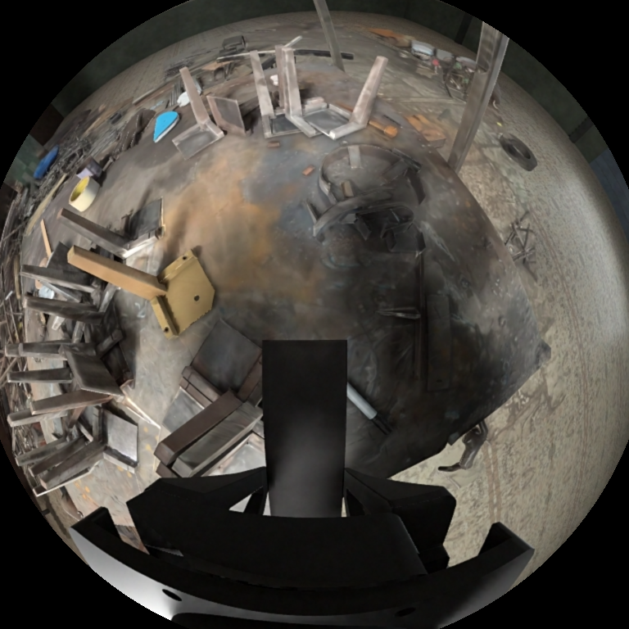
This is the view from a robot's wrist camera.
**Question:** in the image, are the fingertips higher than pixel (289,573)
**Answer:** yes

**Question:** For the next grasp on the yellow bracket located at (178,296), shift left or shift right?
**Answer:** left

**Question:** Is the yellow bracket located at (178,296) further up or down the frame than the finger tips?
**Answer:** up

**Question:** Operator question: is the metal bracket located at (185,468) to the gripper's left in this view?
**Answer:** yes

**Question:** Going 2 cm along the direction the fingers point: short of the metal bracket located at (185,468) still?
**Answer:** yes

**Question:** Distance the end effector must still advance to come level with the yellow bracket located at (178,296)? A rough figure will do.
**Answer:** 0.23 m

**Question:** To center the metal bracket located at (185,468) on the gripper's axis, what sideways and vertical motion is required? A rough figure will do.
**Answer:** 0.10 m left, then 0.03 m down

